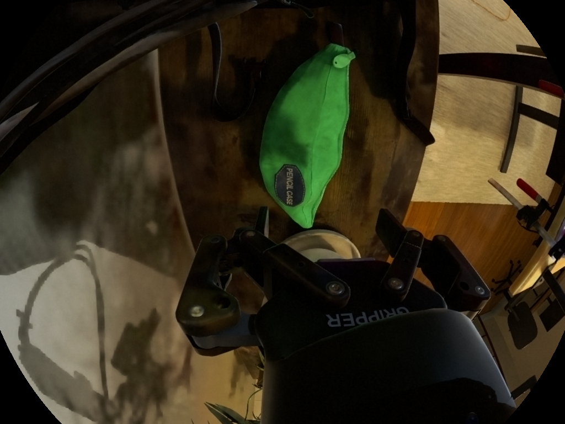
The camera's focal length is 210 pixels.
1. What distance separates the green potted plant at <224, 411> from the camera in centimetres?
13.3 centimeters
2. how far the green potted plant at <224, 411> from pixel <228, 372>
(in centimetres)
57.2 centimeters
3. Give the depth of pixel <421, 219> relative to the camera. (in centimetres)
122.5 centimeters
4. How far away from the viewer does pixel <241, 94> sit in centimetres?
21.0 centimeters
5. Please compare pixel <466, 198> and pixel <432, 55> and say which is nearer to the camera.
pixel <432, 55>
6. How much is the distance from pixel <432, 55> to pixel <421, 219> in centimetres?
132.8 centimeters
7. Identify whichever of pixel <228, 372> and pixel <359, 311> lies farther from the camera.
pixel <228, 372>
8. Pixel <150, 283> is how far from the camera in centimetres?
24.1 centimeters
